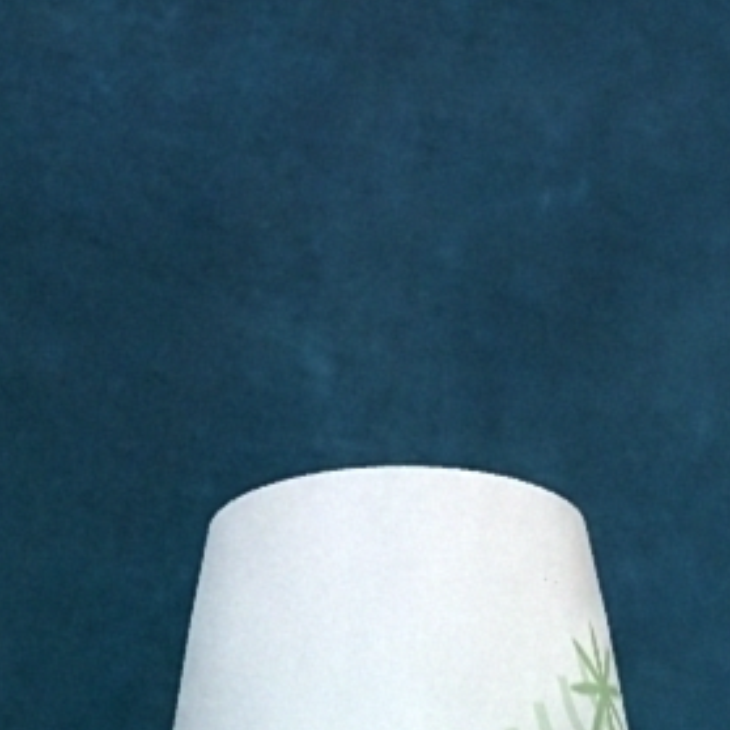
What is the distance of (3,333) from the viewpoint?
7.81 inches

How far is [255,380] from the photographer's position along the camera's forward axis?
196 mm

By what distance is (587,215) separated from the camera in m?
0.191

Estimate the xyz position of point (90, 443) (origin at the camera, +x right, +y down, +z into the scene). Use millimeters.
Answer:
(-58, 17, 198)

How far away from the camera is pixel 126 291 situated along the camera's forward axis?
197 millimetres

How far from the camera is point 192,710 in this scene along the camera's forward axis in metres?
0.106

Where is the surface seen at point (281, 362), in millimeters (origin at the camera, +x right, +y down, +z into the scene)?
(-17, 0, 196)

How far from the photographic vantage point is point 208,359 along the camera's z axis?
19.6cm

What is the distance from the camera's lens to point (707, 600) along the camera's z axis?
0.632 feet

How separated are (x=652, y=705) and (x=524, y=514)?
11.0 centimetres

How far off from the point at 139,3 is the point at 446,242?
0.078 meters

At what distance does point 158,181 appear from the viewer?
0.195m

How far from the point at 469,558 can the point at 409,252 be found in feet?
0.330

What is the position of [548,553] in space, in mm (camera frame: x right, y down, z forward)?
(22, 23, 109)

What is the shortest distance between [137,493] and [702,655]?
126 mm

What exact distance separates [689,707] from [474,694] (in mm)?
122

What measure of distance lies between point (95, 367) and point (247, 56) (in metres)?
0.071

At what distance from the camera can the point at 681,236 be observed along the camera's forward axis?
19.0cm
